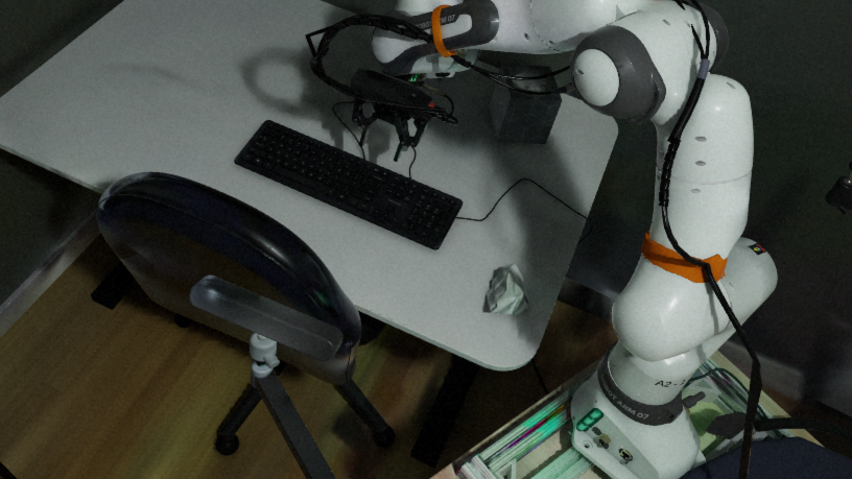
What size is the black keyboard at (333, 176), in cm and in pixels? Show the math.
Physical span ≈ 45.4 cm
Opposite edges: (249, 140), (450, 226)
Span in the image = √((450 − 249)² + (226 − 140)²) = 219 px
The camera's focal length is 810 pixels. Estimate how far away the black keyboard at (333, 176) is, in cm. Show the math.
Depth = focal length × physical span / span in the image = 810 × 45.4 / 219 = 167.9 cm
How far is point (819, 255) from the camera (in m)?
1.97
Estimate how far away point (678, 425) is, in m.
1.22
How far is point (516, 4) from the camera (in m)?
1.08
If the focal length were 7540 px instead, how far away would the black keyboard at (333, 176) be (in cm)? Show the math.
Depth = focal length × physical span / span in the image = 7540 × 45.4 / 219 = 1563.1 cm
